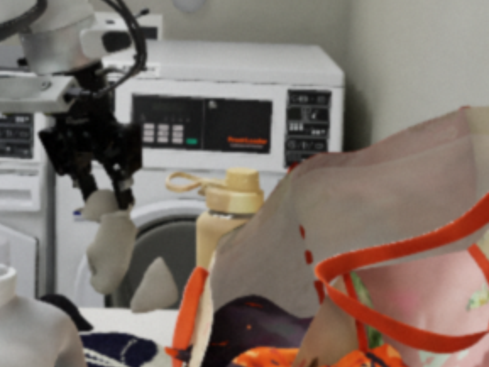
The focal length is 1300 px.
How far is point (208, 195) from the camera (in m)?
1.578
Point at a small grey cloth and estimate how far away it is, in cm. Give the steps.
Location: (107, 259)
Edges: (88, 245), (135, 235)
Apparent size = √((135 - 88)² + (245 - 235)²) = 48 px
Physical size ≈ 5.6 cm
Depth = focal length × physical size / apparent size = 1300 × 5.6 / 48 = 151.7 cm
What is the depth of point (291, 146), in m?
3.177
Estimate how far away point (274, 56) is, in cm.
347.1
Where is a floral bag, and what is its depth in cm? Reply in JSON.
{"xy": [466, 254], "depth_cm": 118.6}
